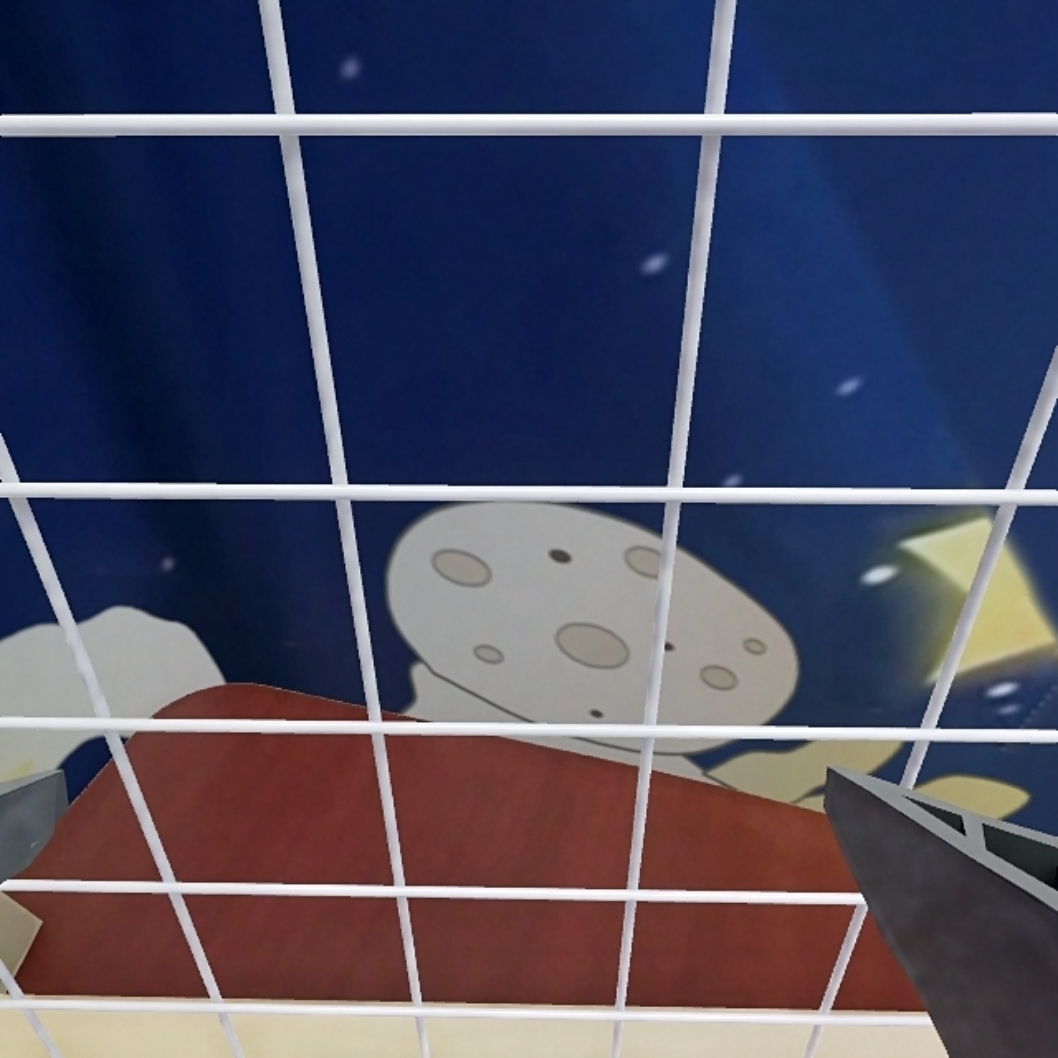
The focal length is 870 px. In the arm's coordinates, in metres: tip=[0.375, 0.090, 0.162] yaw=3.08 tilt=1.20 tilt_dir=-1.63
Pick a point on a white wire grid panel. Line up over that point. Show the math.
White wire grid panel: pixel (271, 20)
Spot straight below the gripper: below the image
Error right in the image ≈ -0.019 m
Error up in the image ≈ 0.054 m
Image right, in the arm's axes = (cos(yaw), sin(yaw)) = (cos(3.08), sin(3.08)) = (-0.998, 0.062)
Image up, in the arm's axes = (-sin(yaw), cos(yaw)) = (-0.062, -0.998)
Move = error right × image right + error up × image up = -0.019 × (-0.998, 0.062) + 0.054 × (-0.062, -0.998) = (0.016, -0.055) m
Goal = tip + move = (0.375, 0.090) + (0.016, -0.055) = (0.391, 0.035) m
Distance to move = √(0.016² + (-0.055)²) = 0.057 m
Already lined up (within 0.02 m)? 0.057 ≥ 0.02, so no
